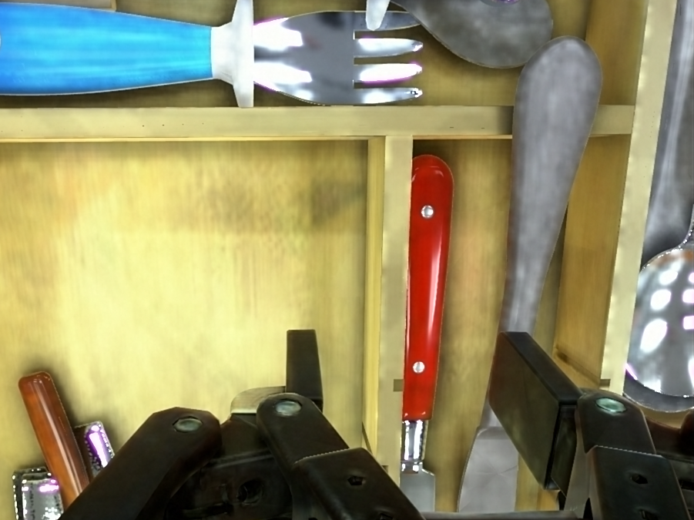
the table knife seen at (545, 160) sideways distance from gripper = 1.5 inches right
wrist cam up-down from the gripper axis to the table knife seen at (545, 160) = 1.9 inches up
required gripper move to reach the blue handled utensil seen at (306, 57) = 0.9 inches left; 2.9 inches up; 2.3 inches forward
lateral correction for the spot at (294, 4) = 1.0 inches left
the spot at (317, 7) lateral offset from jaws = 0.7 inches left
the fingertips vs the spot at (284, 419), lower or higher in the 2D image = Higher
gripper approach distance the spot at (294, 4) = 2.5 inches
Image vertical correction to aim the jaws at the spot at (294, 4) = Up
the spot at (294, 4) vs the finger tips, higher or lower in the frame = Higher
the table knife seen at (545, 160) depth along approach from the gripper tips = 0.7 inches
